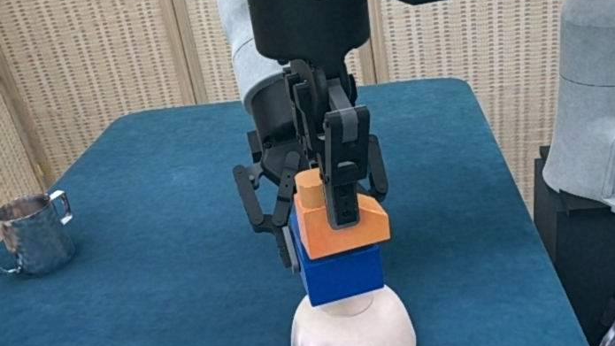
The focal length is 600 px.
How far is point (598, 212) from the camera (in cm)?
69.9
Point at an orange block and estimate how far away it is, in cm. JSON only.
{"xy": [312, 204], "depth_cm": 42.2}
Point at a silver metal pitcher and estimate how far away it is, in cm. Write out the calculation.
Position in the image: (43, 228)
Endpoints: (37, 194), (37, 275)
Size in the image = 275 − 194 = 81 px
Actual size ≈ 10.4 cm
Depth = focal length × actual size ÷ size in the image = 600 × 10.4 ÷ 81 = 77.0 cm
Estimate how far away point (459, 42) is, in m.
1.51
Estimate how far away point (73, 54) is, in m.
1.64
